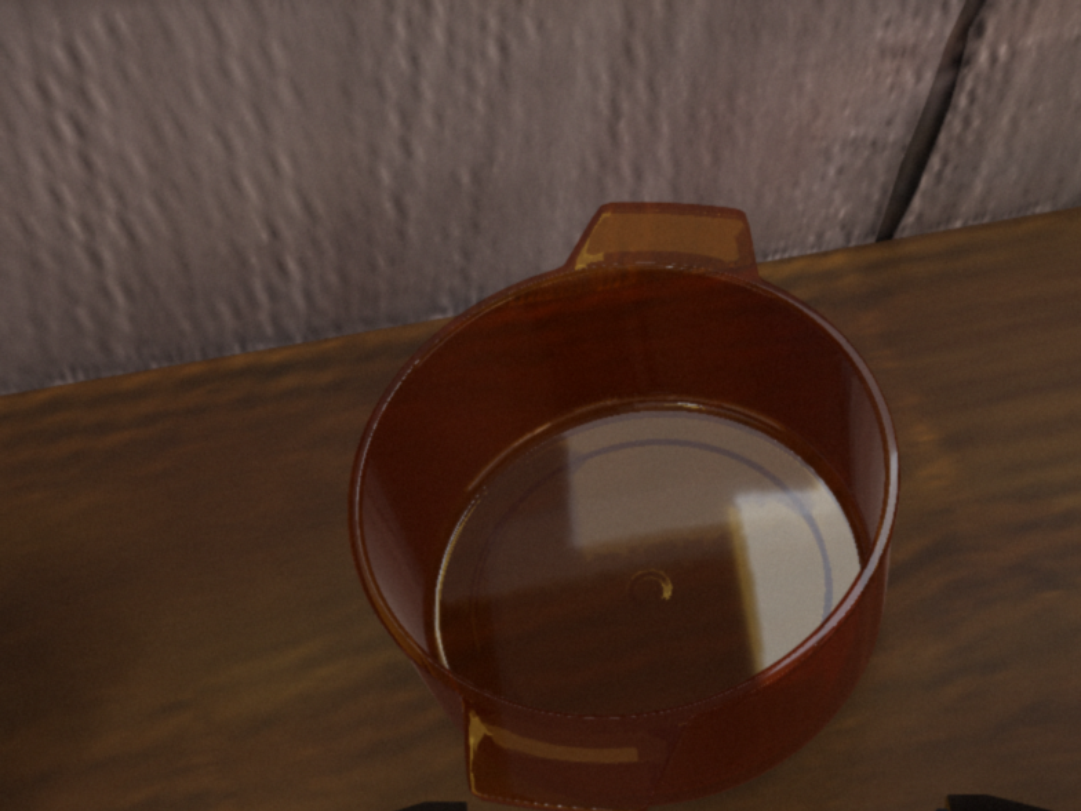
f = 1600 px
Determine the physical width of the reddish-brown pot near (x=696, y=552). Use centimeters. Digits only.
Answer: 8.4
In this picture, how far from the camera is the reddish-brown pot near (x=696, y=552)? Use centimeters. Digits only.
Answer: 27.9
